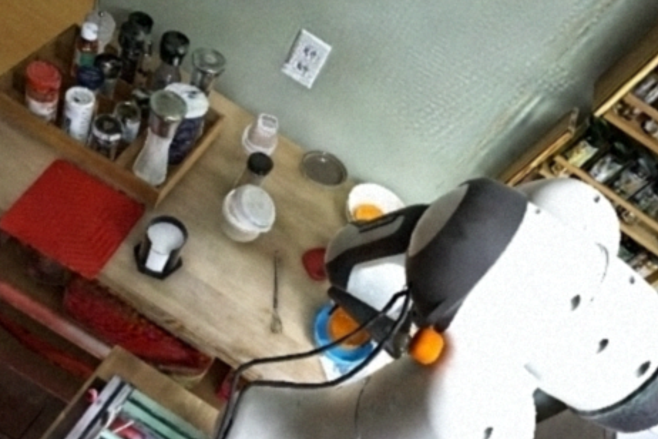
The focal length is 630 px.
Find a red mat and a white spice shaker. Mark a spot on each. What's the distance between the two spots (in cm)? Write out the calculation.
Red mat: at (81, 208), depth ≈ 110.0 cm
White spice shaker: at (79, 114), depth ≈ 109.1 cm
Gap across the image ≈ 16.4 cm
Depth gap = 110.0 − 109.1 = 0.9 cm
Distance = √(gap across the image² + depth gap²) = √(16.4² + 0.9²) = 16.4 cm
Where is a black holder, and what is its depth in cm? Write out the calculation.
Position in the image: (175, 260)
Opposite edges: (153, 277), (166, 215)
Span in the image = √((166 − 153)² + (277 − 215)²) = 63 px
Real span ≈ 11.1 cm
Distance = focal length × real span ÷ span in the image = 630 × 11.1 ÷ 63 = 111.0 cm
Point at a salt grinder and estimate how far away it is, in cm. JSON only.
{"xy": [154, 166], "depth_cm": 114.1}
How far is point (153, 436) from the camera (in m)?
0.962
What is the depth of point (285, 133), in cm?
140.4
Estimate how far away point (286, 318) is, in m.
1.138
